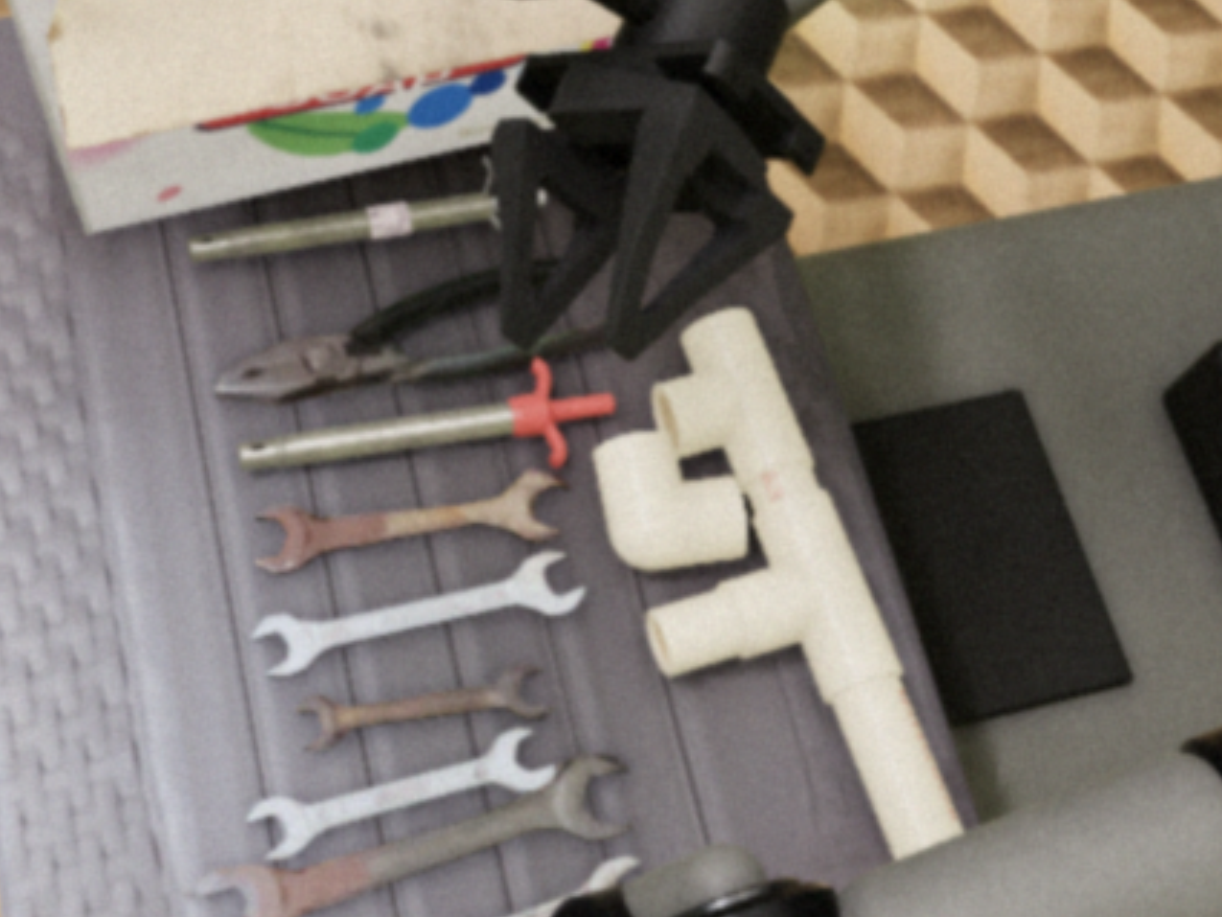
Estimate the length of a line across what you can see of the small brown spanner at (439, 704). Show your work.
Physical size ≈ 9.0 cm
Endpoints: (319, 721), (520, 694)
Size in the image = √((520 − 319)² + (721 − 694)²) = 203 px
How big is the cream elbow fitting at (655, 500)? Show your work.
Physical size ≈ 6.4 cm
Endpoints: (604, 511), (738, 484)
Size in the image = √((738 − 604)² + (511 − 484)²) = 137 px
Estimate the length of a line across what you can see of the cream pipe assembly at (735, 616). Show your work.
Physical size ≈ 10.3 cm
Endpoints: (652, 651), (859, 564)
Size in the image = √((859 − 652)² + (651 − 564)²) = 225 px
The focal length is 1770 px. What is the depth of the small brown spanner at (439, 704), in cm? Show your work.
Distance = focal length × physical size / size in the image = 1770 × 9.0 / 203 = 78.5 cm
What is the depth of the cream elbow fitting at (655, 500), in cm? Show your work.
Distance = focal length × physical size / size in the image = 1770 × 6.4 / 137 = 82.7 cm
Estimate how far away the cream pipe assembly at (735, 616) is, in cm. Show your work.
Distance = focal length × physical size / size in the image = 1770 × 10.3 / 225 = 81.0 cm
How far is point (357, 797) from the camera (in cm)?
77.1
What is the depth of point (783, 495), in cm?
81.8
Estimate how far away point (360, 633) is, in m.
0.801
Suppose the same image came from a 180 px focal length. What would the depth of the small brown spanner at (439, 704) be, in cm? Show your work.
Distance = focal length × physical size / size in the image = 180 × 9.0 / 203 = 8.0 cm
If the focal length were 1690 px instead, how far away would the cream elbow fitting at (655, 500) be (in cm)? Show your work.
Distance = focal length × physical size / size in the image = 1690 × 6.4 / 137 = 78.9 cm
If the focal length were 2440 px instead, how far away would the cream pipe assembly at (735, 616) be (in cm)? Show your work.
Distance = focal length × physical size / size in the image = 2440 × 10.3 / 225 = 111.7 cm
